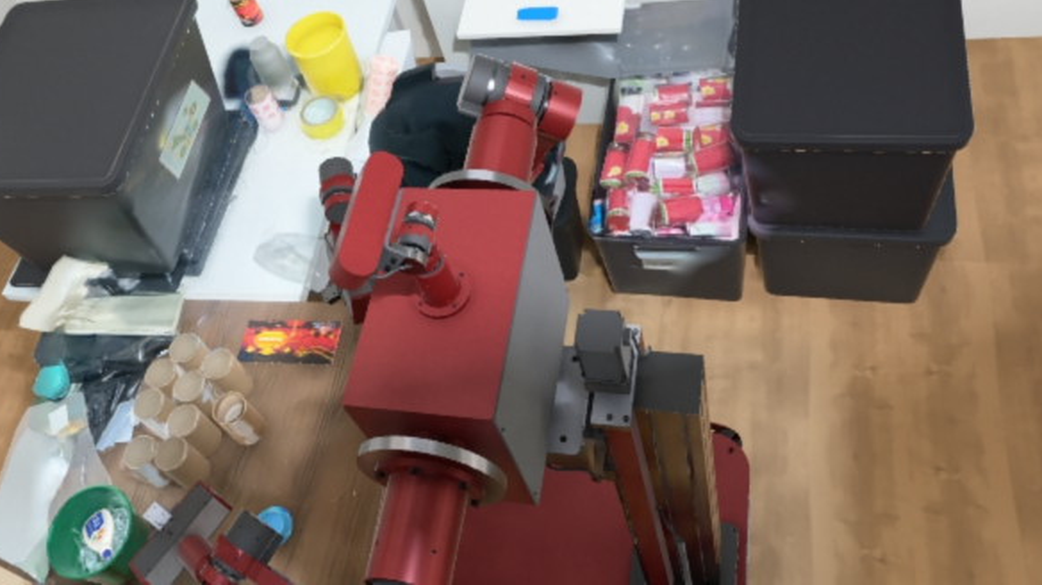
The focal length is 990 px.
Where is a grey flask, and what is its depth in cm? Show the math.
Pixel: (261, 57)
Edges: (255, 37), (293, 105)
Span in the image = √((293 − 255)² + (105 − 37)²) = 78 px
Physical span ≈ 19.3 cm
Depth = focal length × physical span / span in the image = 990 × 19.3 / 78 = 245.0 cm
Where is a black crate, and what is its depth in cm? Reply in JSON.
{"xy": [125, 109], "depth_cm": 187.3}
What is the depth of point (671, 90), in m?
2.525
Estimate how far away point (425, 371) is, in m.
1.114
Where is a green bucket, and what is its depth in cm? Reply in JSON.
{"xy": [88, 500], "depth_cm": 172.9}
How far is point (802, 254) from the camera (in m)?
2.305
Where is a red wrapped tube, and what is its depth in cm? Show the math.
Pixel: (682, 209)
Edges: (657, 202), (735, 202)
Span in the image = 735 − 657 = 78 px
Physical span ≈ 18.2 cm
Depth = focal length × physical span / span in the image = 990 × 18.2 / 78 = 231.0 cm
